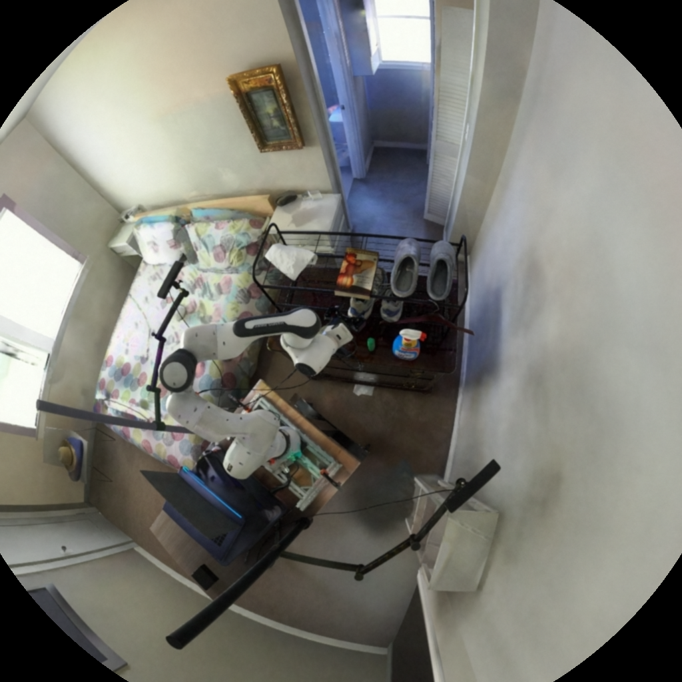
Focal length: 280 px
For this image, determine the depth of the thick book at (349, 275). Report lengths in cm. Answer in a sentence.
The picture puts the thick book at (349, 275) at a depth of 101.0 cm.
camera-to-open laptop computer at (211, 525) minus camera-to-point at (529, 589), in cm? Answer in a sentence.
The additional distance from the camera to the open laptop computer at (211, 525), beyond the point at (529, 589), is 31.9 cm.
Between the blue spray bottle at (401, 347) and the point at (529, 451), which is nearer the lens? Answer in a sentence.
Depth-wise, of the point at (529, 451) and the blue spray bottle at (401, 347), the nearer is the point at (529, 451).
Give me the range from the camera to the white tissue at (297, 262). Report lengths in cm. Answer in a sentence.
The distance between the lens and the white tissue at (297, 262) is 108.2 cm.
